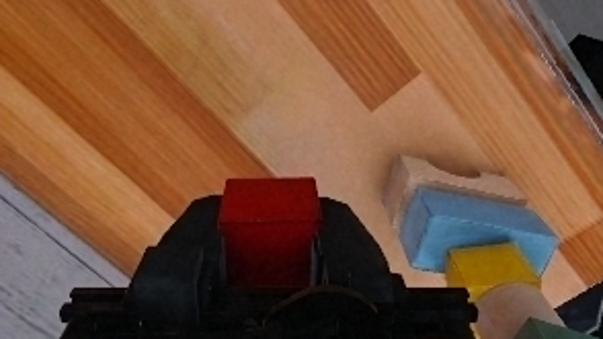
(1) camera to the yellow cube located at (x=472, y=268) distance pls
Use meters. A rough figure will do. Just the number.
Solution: 0.21
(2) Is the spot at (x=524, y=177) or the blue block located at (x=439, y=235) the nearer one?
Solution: blue block located at (x=439, y=235)
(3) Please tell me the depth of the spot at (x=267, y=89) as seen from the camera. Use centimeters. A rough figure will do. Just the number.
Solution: 26
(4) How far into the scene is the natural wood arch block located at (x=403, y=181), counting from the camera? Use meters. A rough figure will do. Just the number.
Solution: 0.25
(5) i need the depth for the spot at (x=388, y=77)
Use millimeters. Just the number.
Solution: 255
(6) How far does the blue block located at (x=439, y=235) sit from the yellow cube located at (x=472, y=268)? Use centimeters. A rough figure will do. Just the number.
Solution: 2
